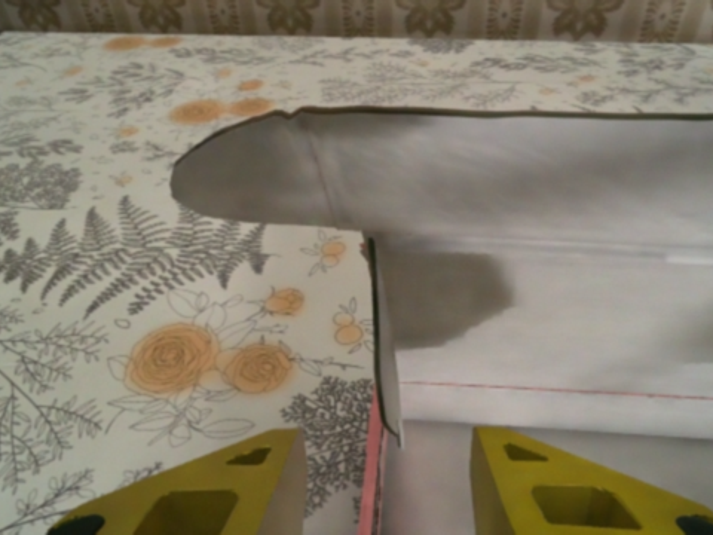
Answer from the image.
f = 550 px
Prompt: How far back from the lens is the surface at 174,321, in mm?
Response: 264 mm

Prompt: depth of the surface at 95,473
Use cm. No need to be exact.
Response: 21 cm

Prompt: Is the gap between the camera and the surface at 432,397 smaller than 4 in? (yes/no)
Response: no

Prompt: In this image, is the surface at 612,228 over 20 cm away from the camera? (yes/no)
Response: no

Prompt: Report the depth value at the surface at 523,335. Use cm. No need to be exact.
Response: 12 cm

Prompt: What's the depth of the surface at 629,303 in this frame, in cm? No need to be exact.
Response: 10 cm

